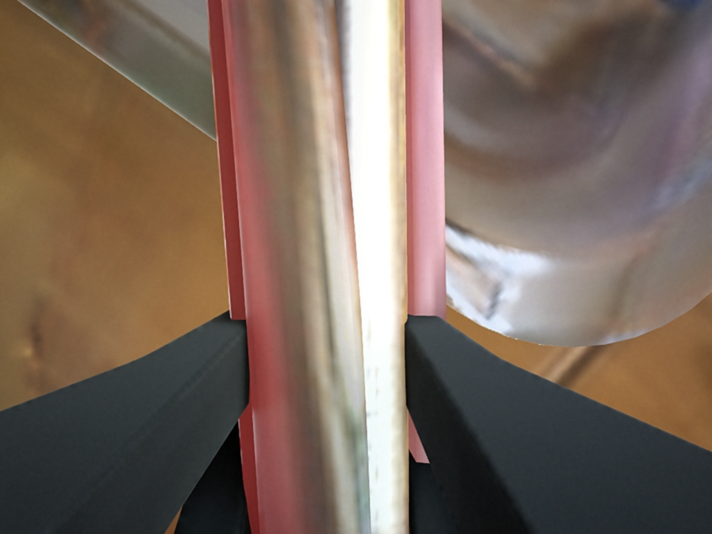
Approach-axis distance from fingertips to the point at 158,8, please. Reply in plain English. The axial distance from the jaws to the point at 158,8 is 61 mm.
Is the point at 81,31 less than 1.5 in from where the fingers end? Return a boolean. false
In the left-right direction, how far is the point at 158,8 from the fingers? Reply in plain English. Relative to the jaws, the side-to-side position of the point at 158,8 is 33 mm left.
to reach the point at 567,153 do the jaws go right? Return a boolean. true
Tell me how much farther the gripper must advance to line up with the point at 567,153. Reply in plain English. The approach-axis offset between the TCP and the point at 567,153 is 84 mm.
